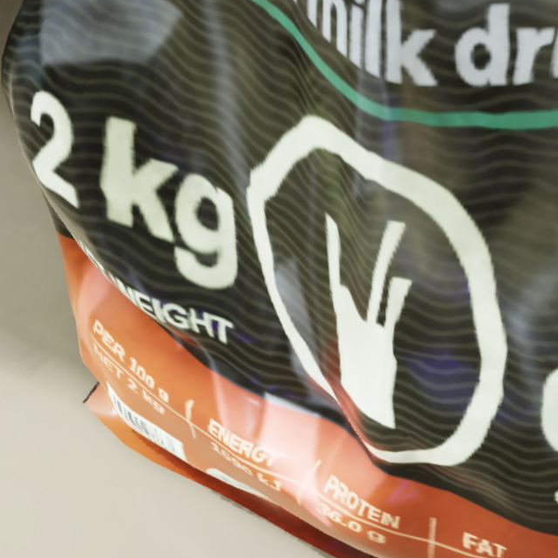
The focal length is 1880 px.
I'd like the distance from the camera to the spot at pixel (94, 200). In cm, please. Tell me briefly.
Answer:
Depth: 59.3 cm.
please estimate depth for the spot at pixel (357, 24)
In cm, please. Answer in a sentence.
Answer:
I'd say 48.3 cm.
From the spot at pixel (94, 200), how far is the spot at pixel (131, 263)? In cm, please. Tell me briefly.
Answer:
Approximately 2.4 cm.
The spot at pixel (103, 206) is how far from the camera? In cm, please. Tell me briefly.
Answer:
Roughly 59.3 cm from the viewpoint.
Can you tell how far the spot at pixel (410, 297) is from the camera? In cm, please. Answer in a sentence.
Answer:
It's about 51.9 cm away.
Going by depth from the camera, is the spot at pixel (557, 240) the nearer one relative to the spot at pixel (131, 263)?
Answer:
yes
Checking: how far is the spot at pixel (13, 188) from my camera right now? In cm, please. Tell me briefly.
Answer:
Roughly 80.9 cm from the viewpoint.
